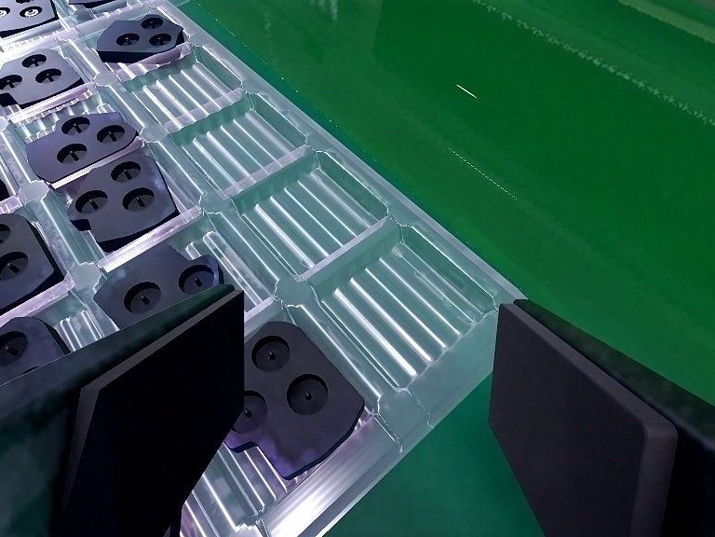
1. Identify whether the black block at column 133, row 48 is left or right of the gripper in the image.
From what I can see, left.
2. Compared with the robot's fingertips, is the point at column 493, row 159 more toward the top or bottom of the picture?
The point at column 493, row 159 is closer to the top edge than the robot's fingertips.
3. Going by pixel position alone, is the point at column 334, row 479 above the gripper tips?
Nope.
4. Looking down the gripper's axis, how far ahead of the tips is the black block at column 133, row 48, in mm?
162 mm ahead.
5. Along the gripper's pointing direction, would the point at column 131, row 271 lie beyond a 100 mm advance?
Nope
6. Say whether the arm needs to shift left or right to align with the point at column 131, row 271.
Left, no doubt.
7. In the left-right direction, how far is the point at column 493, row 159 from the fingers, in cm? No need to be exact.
6 cm to the right to line up with the point at column 493, row 159.
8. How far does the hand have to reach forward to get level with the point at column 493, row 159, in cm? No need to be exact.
It's 13 cm.
